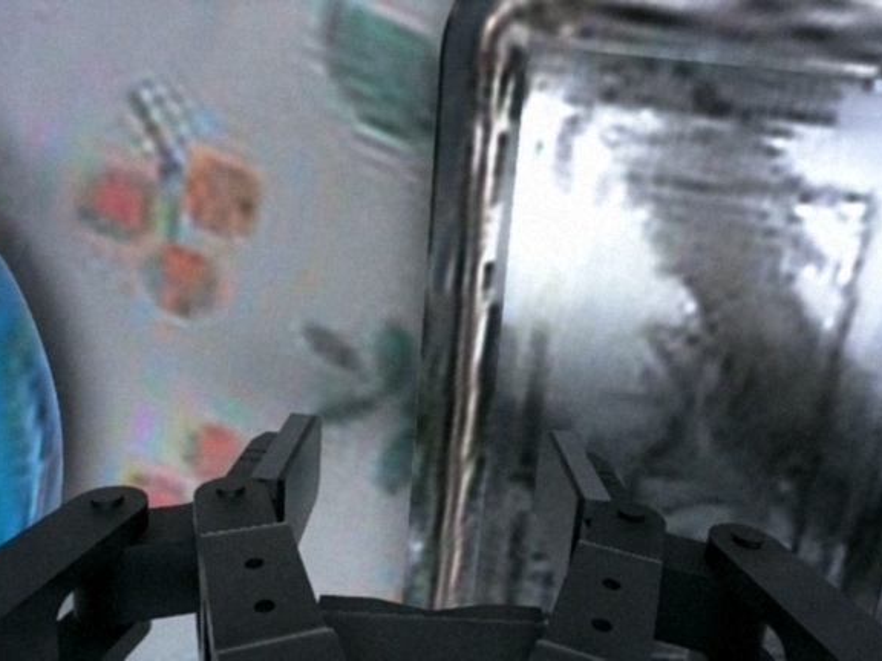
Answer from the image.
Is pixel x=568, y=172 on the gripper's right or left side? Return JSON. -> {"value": "right"}
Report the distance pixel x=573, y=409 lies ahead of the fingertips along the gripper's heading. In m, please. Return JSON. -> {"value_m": 0.048}
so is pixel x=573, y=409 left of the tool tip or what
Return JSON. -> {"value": false}
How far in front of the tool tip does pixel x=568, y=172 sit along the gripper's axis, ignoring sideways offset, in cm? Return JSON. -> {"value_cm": 4.8}
